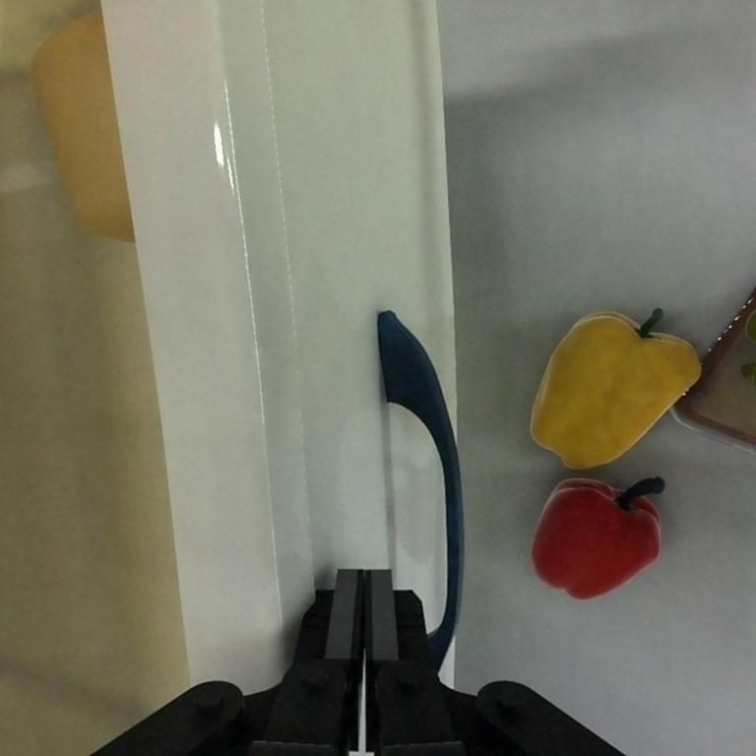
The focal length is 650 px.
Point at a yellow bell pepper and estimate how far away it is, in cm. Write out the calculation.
Pixel: (596, 369)
Edges: (543, 446), (655, 332)
Apparent size = √((655 - 543)² + (446 - 332)²) = 160 px
True size ≈ 8.3 cm
Distance = focal length · true size / apparent size = 650 · 8.3 / 160 = 33.7 cm
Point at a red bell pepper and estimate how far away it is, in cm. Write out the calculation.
Pixel: (625, 525)
Edges: (532, 540), (660, 537)
Apparent size = √((660 - 532)² + (540 - 537)²) = 128 px
True size ≈ 6.8 cm
Distance = focal length · true size / apparent size = 650 · 6.8 / 128 = 34.5 cm
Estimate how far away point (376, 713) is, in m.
0.121
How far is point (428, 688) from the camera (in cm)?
12.0
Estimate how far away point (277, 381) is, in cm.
13.5
